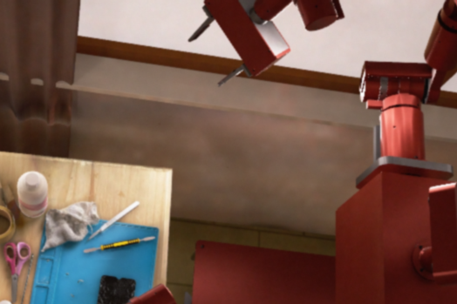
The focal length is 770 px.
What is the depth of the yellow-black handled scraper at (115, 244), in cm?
160.3
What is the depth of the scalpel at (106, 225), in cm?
167.2
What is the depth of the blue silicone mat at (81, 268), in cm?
157.3
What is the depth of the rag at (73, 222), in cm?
158.1
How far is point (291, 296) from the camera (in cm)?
224.4
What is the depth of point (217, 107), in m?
1.719
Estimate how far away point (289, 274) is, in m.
2.268
